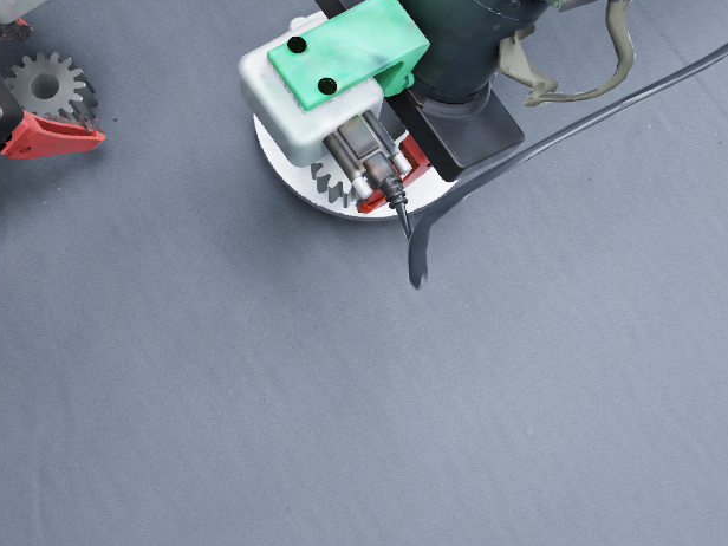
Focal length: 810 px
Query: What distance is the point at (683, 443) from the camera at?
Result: Approx. 17.9 in
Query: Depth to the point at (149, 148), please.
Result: Approx. 19.1 in
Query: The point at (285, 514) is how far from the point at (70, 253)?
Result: Approx. 7.4 in
